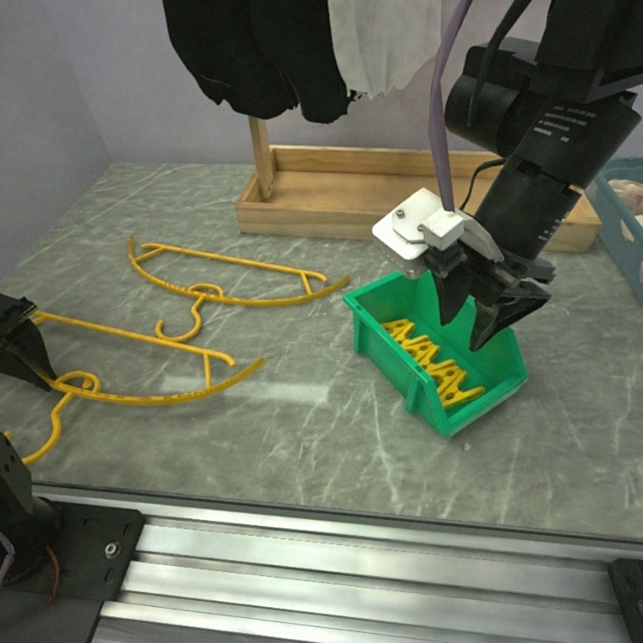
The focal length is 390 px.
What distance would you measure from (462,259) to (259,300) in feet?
1.17

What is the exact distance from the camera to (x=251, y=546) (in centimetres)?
35.4

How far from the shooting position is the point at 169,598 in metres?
0.34

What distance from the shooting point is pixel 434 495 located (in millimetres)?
379

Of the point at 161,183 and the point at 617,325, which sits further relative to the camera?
the point at 161,183

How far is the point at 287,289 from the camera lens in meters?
0.59

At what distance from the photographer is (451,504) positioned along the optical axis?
0.37 meters

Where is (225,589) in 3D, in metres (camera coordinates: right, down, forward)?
(-0.081, 0.226, 0.332)

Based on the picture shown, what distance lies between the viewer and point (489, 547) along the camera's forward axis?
0.35 m

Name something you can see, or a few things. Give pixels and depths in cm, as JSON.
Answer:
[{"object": "yellow clip", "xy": [468, 397], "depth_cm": 43.5}, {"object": "yellow hanger", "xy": [52, 443], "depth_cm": 40.1}]

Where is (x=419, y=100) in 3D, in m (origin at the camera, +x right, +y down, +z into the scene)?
(0.188, -0.423, 0.753)

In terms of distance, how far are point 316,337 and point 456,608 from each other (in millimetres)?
313

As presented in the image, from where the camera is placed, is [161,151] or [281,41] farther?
[161,151]

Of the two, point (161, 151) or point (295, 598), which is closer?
point (295, 598)

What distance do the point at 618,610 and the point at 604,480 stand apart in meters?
0.11

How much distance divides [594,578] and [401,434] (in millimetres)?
195

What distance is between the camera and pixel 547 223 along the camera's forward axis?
27.6cm

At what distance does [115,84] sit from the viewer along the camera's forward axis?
78.3cm
